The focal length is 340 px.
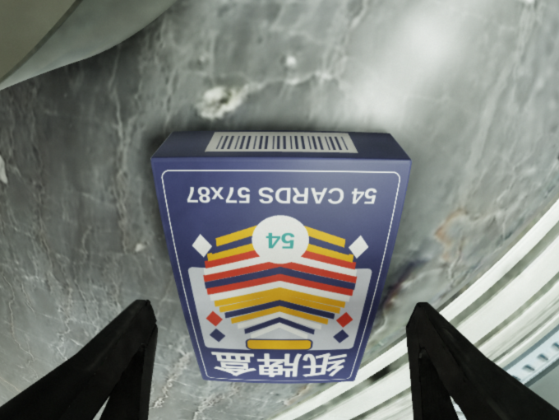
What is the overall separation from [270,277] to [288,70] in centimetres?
5.3

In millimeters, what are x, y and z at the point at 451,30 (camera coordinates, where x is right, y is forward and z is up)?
(45, 72, 45)

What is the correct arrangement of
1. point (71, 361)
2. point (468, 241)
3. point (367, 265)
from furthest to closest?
point (468, 241) → point (367, 265) → point (71, 361)

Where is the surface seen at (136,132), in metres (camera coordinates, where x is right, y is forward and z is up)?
(-0.040, 0.088, 0.021)

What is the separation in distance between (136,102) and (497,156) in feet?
0.351

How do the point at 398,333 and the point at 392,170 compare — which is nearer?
the point at 392,170

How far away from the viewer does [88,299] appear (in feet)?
0.411

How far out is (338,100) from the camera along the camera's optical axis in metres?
0.084

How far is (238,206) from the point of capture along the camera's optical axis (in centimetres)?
7.8

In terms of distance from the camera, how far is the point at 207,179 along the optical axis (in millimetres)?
75

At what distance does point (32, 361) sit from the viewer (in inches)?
6.40

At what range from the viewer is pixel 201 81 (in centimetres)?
8.1

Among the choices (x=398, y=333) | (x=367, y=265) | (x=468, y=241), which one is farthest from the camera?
(x=398, y=333)

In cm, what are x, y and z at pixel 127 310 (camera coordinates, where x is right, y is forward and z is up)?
(-4.5, 9.3, -3.0)

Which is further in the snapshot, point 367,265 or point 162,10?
point 367,265

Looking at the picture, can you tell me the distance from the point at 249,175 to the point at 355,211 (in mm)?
26

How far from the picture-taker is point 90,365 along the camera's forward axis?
67 millimetres

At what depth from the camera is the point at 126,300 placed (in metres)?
0.124

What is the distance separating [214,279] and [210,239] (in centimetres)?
1.4

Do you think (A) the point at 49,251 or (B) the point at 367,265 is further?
(A) the point at 49,251

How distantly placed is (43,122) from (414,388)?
0.461ft

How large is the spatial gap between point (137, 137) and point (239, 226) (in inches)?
1.53

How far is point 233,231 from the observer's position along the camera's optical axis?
0.270 feet
